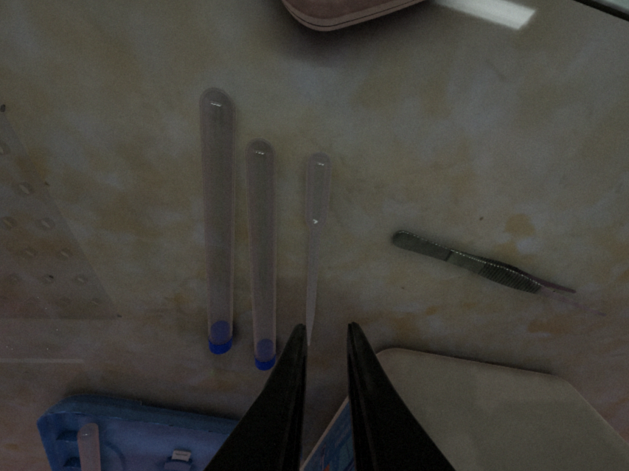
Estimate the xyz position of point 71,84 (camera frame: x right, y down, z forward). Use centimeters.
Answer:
(-9.8, -6.1, 11.0)

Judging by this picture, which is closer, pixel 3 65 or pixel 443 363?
pixel 3 65

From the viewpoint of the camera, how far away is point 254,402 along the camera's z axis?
61 millimetres

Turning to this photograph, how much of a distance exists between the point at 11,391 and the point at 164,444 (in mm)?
144

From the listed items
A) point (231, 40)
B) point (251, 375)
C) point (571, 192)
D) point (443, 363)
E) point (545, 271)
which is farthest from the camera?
point (251, 375)

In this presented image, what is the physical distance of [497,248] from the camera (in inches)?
5.62

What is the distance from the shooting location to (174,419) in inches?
8.86

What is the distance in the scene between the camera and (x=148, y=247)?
14.9cm

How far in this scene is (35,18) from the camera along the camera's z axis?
0.10 metres

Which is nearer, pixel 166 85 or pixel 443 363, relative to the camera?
pixel 166 85

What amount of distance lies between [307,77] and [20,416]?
40.1cm

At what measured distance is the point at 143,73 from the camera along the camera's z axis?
0.352 ft

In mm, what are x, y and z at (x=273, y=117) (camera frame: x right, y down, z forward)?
(-17, -51, 113)

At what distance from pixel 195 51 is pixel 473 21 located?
10.7 cm

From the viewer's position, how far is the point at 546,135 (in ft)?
0.37

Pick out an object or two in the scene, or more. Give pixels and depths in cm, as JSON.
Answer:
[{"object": "metal tweezers", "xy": [518, 278], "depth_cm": 13.7}, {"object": "clear plastic rack", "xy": [6, 281], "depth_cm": 15.7}, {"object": "plastic dropper", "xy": [315, 194], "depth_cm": 11.6}]

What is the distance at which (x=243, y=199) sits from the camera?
0.13m

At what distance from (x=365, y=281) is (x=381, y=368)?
0.291 feet
